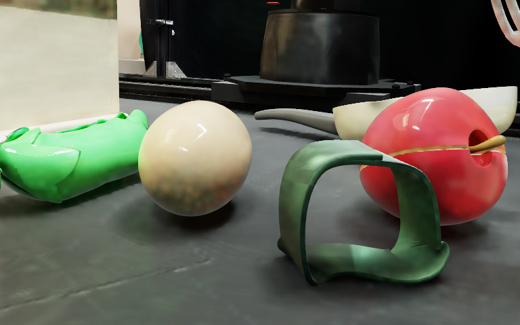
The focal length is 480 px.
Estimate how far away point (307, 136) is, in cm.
38.8
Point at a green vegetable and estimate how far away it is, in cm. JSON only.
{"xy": [44, 164], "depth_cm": 18.1}
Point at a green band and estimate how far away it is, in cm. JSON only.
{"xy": [418, 245], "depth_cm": 15.4}
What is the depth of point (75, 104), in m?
0.340
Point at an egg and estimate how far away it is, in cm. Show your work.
Location: (187, 142)
Edges: (156, 119), (233, 196)
Size in the image = sqrt((233 - 156)^2 + (196 - 119)^2) = 109 px
Real size: about 4.1 cm
Depth = focal length * real size / size in the image = 480 * 4.1 / 109 = 18.1 cm
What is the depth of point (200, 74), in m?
0.784
